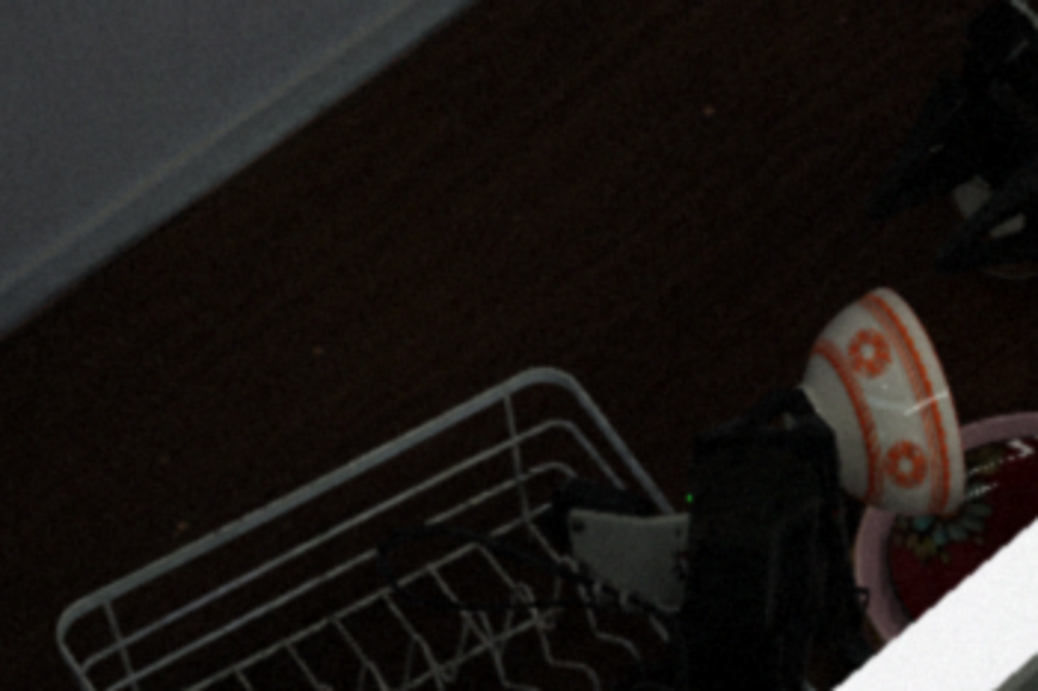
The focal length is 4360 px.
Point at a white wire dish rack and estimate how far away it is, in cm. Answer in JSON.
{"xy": [191, 553], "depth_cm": 223.4}
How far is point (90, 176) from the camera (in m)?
2.512
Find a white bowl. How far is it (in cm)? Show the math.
Pixel: (917, 467)
Endpoints: (840, 311), (932, 513)
Apparent size = √((932 − 840)² + (513 − 311)²) = 222 px
Actual size ≈ 10.6 cm
Distance = focal length × actual size / apparent size = 4360 × 10.6 / 222 = 208.2 cm
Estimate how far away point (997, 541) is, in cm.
230.3
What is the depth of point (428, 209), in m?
2.519
